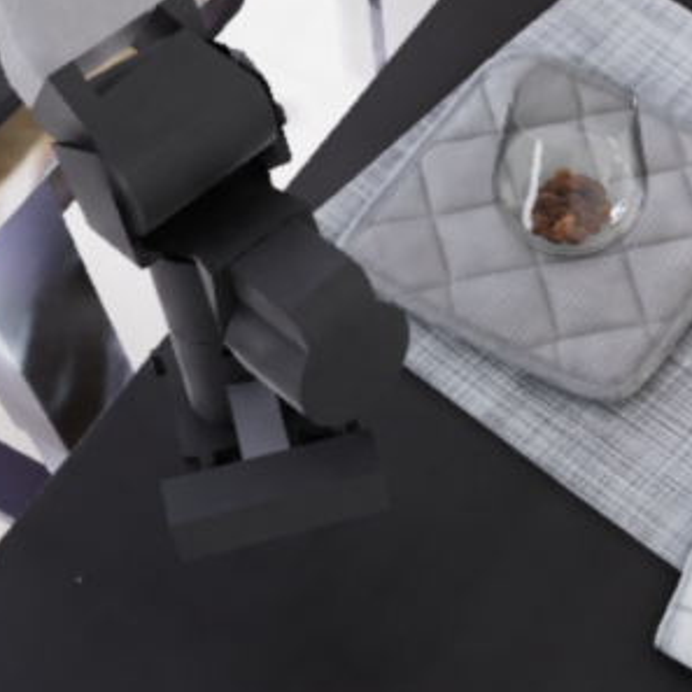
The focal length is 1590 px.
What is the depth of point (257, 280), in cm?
60.9
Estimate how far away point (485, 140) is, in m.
1.00
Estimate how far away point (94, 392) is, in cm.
125.5
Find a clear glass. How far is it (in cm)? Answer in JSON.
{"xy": [551, 133], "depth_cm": 96.2}
